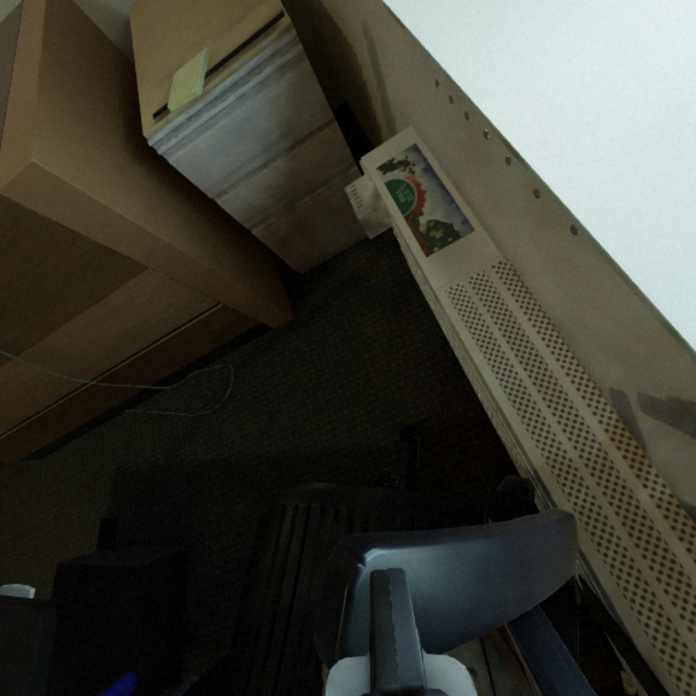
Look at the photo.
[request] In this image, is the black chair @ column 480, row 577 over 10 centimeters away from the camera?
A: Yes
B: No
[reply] A
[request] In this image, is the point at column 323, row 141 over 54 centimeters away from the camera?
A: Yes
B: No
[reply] A
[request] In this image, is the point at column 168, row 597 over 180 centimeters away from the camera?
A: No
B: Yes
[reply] A
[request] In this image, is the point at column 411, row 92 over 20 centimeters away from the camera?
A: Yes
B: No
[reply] A
